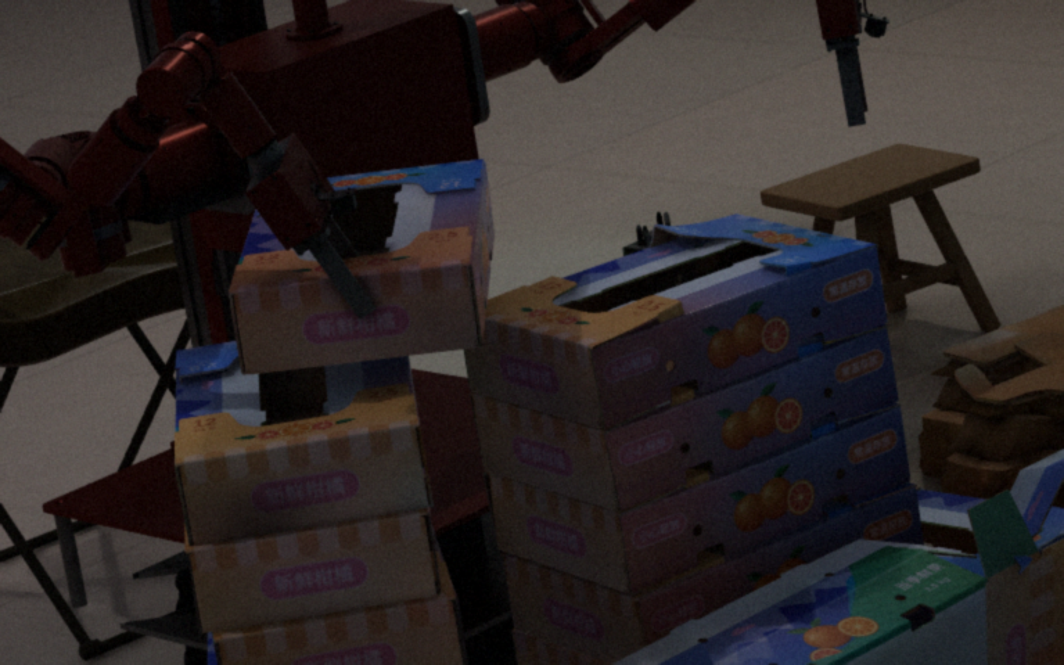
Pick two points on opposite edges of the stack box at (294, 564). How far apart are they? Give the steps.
Real size ≈ 25.0 cm
Edges: (191, 579), (434, 546)
Size in the image = √((434 − 191)² + (579 − 546)²) = 245 px
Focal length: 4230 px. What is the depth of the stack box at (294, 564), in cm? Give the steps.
Depth = focal length × real size ÷ size in the image = 4230 × 25.0 ÷ 245 = 431.6 cm
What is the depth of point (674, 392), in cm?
453.3
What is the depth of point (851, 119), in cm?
490.2
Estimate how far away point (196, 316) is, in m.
5.243
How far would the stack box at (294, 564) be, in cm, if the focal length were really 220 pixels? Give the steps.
Depth = focal length × real size ÷ size in the image = 220 × 25.0 ÷ 245 = 22.4 cm
